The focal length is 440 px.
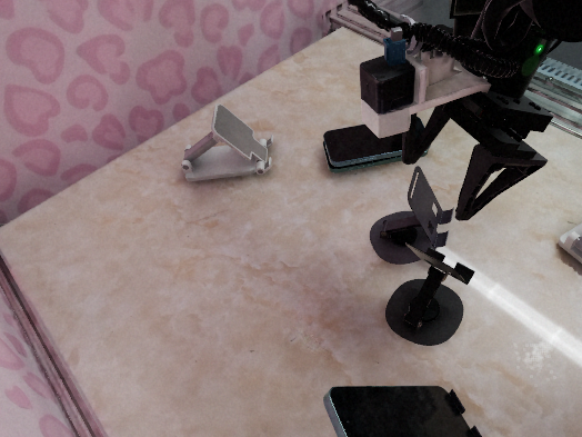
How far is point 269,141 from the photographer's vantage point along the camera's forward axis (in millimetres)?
718

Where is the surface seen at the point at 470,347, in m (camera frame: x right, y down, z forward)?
(0.193, 0.139, 0.442)

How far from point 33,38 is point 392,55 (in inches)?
22.73

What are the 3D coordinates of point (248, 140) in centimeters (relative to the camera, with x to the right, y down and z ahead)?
(-5.7, -10.5, 68.9)

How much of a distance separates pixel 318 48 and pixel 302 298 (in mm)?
548

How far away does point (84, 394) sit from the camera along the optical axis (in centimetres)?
50.0

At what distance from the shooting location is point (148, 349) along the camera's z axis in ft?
1.72

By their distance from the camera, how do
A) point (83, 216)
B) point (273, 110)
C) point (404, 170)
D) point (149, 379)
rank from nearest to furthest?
point (149, 379)
point (404, 170)
point (83, 216)
point (273, 110)

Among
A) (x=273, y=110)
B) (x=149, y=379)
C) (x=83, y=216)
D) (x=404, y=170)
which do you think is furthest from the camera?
(x=273, y=110)

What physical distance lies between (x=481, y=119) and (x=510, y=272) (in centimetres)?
23.7

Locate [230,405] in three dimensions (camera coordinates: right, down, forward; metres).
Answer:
(-0.063, 0.201, 0.454)

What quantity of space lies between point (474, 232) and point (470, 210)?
0.18 metres

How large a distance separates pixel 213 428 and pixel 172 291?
193 millimetres

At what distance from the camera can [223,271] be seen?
57.9 centimetres

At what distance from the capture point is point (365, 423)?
0.28 meters

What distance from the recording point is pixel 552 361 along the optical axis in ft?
1.35

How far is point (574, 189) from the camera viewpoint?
1.826ft

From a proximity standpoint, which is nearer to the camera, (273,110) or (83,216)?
(83,216)

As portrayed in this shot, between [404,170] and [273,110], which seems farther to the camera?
[273,110]

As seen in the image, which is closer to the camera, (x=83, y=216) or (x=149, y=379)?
(x=149, y=379)

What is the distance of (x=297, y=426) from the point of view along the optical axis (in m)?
0.42

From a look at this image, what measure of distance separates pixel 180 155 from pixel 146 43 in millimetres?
187

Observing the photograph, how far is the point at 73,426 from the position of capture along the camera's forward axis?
0.51 metres
